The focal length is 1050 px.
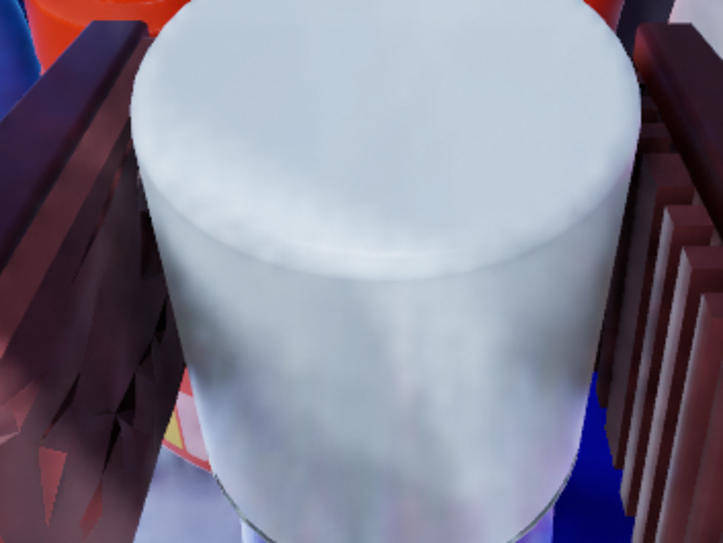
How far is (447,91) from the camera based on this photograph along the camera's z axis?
5.5 cm

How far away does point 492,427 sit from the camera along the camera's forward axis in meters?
0.059

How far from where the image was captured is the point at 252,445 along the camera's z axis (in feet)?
0.210

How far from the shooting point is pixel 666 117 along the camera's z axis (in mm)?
64

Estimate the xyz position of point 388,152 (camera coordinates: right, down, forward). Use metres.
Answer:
(0.001, -0.006, 0.052)

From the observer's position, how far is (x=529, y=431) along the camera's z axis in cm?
6.2

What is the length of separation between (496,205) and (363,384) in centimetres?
1.2

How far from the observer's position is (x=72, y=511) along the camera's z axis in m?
0.049

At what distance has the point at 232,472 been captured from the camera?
7.0cm

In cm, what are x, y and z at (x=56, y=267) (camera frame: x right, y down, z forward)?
(-1.4, 0.0, 4.8)

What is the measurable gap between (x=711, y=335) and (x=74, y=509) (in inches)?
1.19

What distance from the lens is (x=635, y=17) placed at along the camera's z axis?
38.2cm

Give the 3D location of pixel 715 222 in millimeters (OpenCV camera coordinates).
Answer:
(19, -3, 53)

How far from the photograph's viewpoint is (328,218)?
0.050 m
